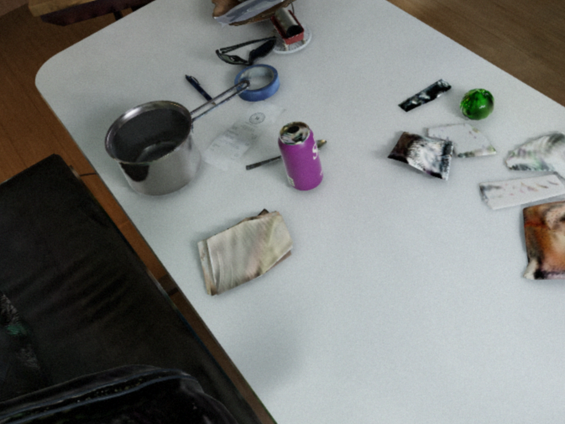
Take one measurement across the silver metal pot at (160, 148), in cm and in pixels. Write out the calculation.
Real size ≈ 15.6 cm
Opposite edges: (174, 101), (192, 179)
Apparent size = √((192 − 174)² + (179 − 101)²) = 80 px
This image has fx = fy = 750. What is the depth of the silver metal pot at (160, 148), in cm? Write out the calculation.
Depth = focal length × real size ÷ apparent size = 750 × 15.6 ÷ 80 = 146.2 cm
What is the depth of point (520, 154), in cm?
131.6
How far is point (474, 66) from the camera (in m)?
1.499
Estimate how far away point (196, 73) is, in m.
1.679
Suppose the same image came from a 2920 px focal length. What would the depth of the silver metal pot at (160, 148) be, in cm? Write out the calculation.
Depth = focal length × real size ÷ apparent size = 2920 × 15.6 ÷ 80 = 569.4 cm
